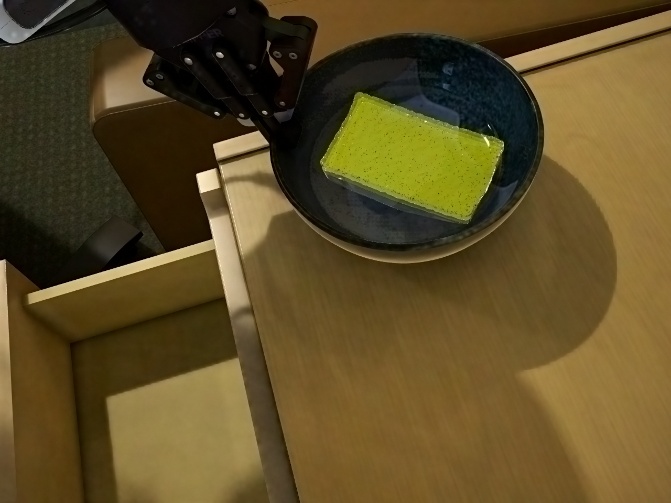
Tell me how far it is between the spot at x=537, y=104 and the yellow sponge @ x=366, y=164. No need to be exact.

Approximately 12cm.

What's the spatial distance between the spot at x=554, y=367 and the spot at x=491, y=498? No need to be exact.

Approximately 10cm.

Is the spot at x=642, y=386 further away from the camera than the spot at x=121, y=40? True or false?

False.

